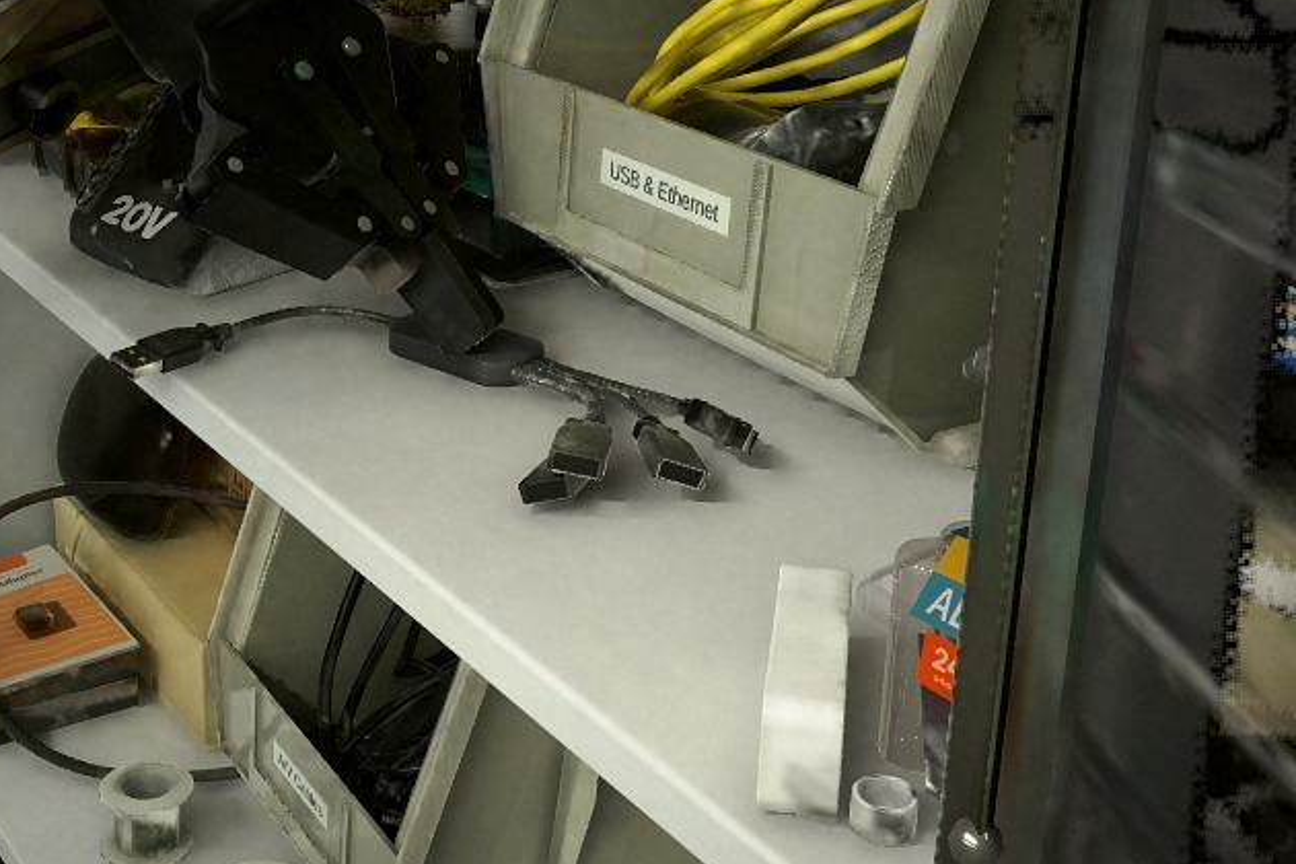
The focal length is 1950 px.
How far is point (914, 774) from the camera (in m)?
0.424
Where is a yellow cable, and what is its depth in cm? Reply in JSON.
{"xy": [706, 42], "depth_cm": 60.1}
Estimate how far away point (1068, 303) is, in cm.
25.5
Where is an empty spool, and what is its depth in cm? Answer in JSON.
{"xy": [138, 832], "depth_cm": 90.2}
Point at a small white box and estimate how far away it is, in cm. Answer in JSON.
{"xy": [815, 723], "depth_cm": 39.7}
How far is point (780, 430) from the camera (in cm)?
60.2
